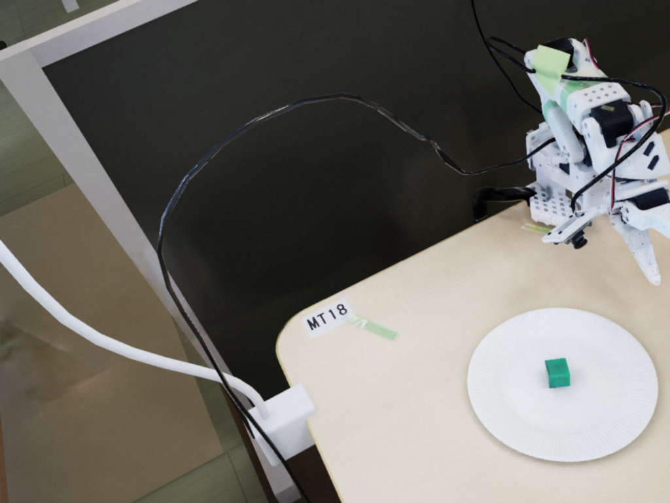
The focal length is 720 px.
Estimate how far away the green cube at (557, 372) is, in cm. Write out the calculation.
Actual size ≈ 2.8 cm
Edge pixels: (555, 358), (559, 387)
Size in pixels = sqrt((559 - 555)^2 + (387 - 358)^2) = 29 px
Depth = focal length * actual size / size in pixels = 720 * 2.8 / 29 = 69.5 cm
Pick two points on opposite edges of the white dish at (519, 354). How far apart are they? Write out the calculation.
Actual size ≈ 17.7 cm
Edge pixels: (467, 384), (657, 384)
Size in pixels = 657 - 467 = 190 px
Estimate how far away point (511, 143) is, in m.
1.389
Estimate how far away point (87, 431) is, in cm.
178.1
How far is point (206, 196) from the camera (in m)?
1.172
